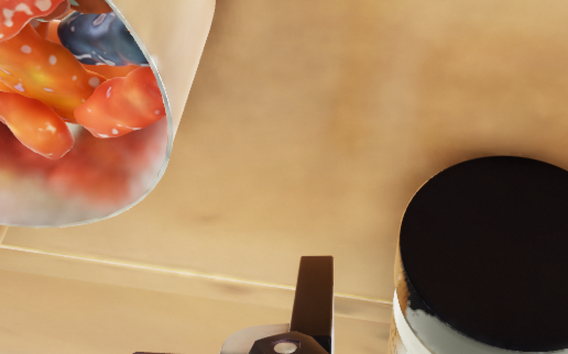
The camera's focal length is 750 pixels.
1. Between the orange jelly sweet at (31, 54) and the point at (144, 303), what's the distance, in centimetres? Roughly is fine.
12cm
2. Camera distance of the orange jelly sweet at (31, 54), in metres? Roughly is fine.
0.13m
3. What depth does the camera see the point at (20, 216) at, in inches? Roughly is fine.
5in
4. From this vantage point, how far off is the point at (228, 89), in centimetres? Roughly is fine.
15cm
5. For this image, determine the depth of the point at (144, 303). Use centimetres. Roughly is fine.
23cm
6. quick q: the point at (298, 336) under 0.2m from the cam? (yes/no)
Yes
